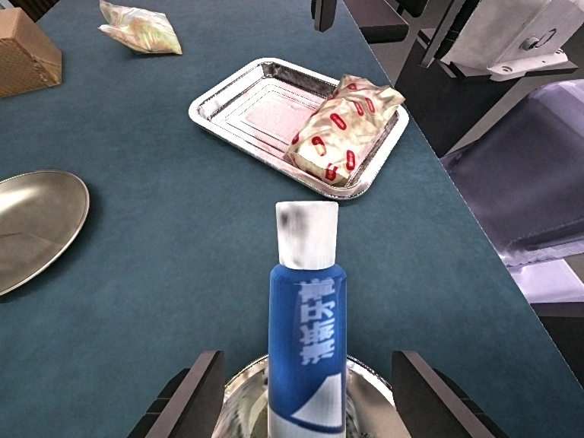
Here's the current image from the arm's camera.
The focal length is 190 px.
does pixel <3, 303> sit further than 90 mm away from the lens
Options: Yes | No
=> Yes
distance from camera to the wrapped bread loaf at pixel <331, 146>?
Options: 177 mm | 257 mm
=> 177 mm
Does the camera see the small plastic packet at pixel <140, 34> from a shorter distance than pixel <315, 376>?
Options: Yes | No
=> No
what is distance of pixel <18, 159> to the camera
Options: 228 mm | 157 mm
=> 228 mm
Pixel <135, 327> and pixel <534, 284>: which one is nearer to the camera?
Options: pixel <135, 327> | pixel <534, 284>
=> pixel <135, 327>
Distance from pixel <338, 201> to the wrapped bread loaf at pixel <331, 146>?
Options: 58 mm | 32 mm | 17 mm
=> 58 mm
Which is the more distant of pixel <338, 201> and pixel <188, 300>?
Options: pixel <188, 300> | pixel <338, 201>
=> pixel <338, 201>
Please give distance of the small plastic packet at pixel <140, 34> from pixel <534, 284>.
Options: 637 mm | 1056 mm
=> 1056 mm
